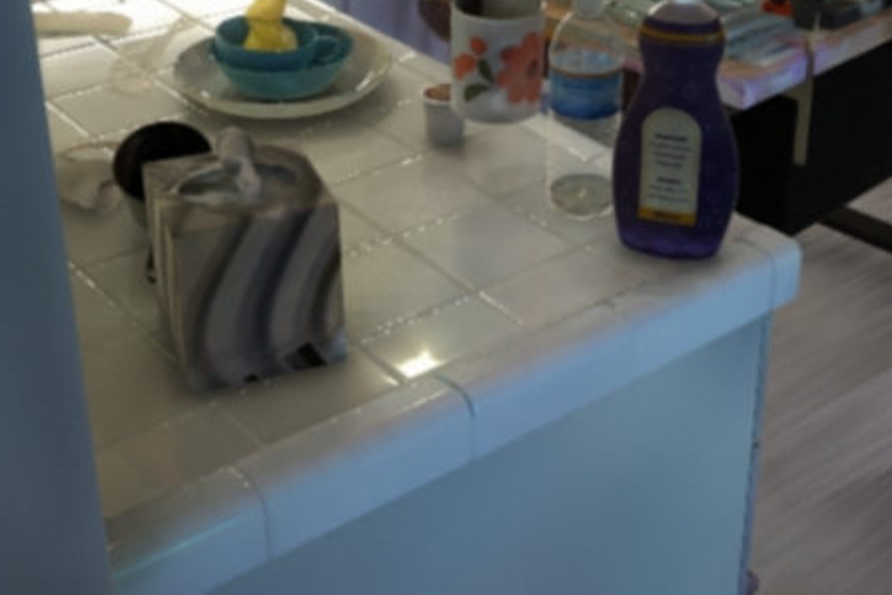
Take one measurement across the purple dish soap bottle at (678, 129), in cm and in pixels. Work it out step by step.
Actual size ~ 9.0 cm
Endpoints: (618, 129), (732, 129)
Apparent size = 732 - 618 = 114 px
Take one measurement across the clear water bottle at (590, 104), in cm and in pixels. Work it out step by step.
Actual size ~ 6.1 cm
Endpoints: (548, 104), (622, 105)
Apparent size = sqrt((622 - 548)**2 + (105 - 104)**2) = 74 px
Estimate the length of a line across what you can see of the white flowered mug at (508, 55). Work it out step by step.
Actual size ~ 8.0 cm
Endpoints: (450, 55), (542, 55)
Apparent size = 542 - 450 = 92 px
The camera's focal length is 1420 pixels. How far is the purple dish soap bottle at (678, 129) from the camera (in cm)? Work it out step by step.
Depth = focal length * actual size / apparent size = 1420 * 9.0 / 114 = 112.1 cm
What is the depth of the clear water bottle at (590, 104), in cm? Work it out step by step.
Depth = focal length * actual size / apparent size = 1420 * 6.1 / 74 = 117.1 cm
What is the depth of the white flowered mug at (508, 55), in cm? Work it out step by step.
Depth = focal length * actual size / apparent size = 1420 * 8.0 / 92 = 123.5 cm
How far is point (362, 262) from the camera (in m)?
1.15
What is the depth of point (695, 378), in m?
1.17
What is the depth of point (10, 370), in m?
0.69
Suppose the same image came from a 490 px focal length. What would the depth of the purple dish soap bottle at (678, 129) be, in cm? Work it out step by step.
Depth = focal length * actual size / apparent size = 490 * 9.0 / 114 = 38.7 cm
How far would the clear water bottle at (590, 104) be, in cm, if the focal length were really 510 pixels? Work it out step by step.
Depth = focal length * actual size / apparent size = 510 * 6.1 / 74 = 42.0 cm
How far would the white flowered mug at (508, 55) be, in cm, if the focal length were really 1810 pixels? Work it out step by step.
Depth = focal length * actual size / apparent size = 1810 * 8.0 / 92 = 157.4 cm
